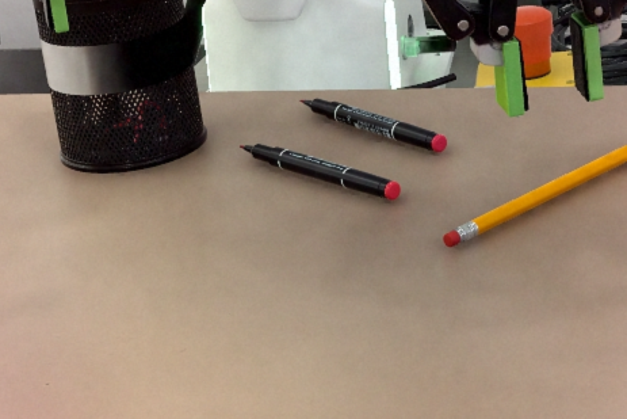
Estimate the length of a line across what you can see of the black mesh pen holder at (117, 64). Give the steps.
Actual size: about 7.8 cm
Opposite edges: (48, 84), (192, 58)
Size in the image = sqrt((192 - 48)^2 + (84 - 58)^2) = 146 px
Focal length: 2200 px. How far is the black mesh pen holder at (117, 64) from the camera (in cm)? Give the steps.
Depth = focal length * actual size / size in the image = 2200 * 7.8 / 146 = 117.5 cm
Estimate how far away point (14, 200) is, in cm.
116.6
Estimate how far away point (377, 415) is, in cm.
86.9
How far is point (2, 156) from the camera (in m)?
1.237
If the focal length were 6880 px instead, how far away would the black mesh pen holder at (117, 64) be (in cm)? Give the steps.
Depth = focal length * actual size / size in the image = 6880 * 7.8 / 146 = 367.6 cm
